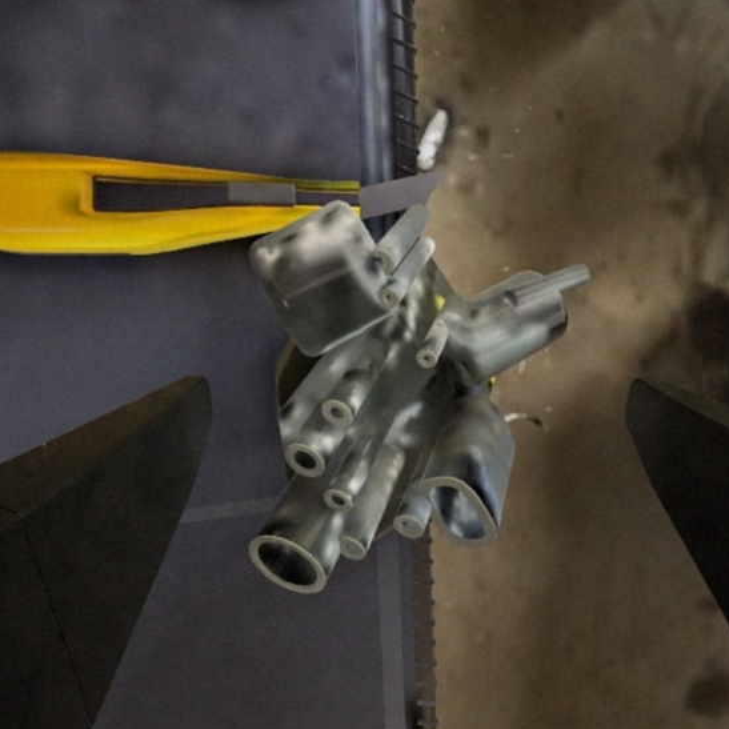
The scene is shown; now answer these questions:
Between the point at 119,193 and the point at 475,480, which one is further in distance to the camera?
the point at 119,193

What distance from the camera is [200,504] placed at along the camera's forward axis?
165 millimetres

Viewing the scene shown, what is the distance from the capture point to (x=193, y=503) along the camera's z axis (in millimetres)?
165

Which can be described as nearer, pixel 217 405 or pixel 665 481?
pixel 665 481

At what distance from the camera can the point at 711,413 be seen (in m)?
0.086

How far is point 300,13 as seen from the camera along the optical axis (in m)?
0.149

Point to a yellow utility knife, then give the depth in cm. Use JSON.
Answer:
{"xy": [93, 212], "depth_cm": 13.2}

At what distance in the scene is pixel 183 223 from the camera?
135 millimetres

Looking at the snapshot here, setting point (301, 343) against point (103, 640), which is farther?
point (301, 343)

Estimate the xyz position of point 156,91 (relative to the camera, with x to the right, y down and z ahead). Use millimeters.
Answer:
(-57, -76, 145)

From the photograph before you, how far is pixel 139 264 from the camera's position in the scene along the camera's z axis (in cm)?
15.2

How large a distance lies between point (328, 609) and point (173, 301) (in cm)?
10.9

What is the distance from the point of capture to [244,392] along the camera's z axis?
0.162m

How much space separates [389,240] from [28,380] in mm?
115

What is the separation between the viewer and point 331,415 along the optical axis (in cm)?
9.8

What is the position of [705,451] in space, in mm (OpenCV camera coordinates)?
(55, 14, 85)

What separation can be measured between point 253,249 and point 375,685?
6.18 inches

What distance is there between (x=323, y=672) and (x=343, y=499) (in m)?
0.113
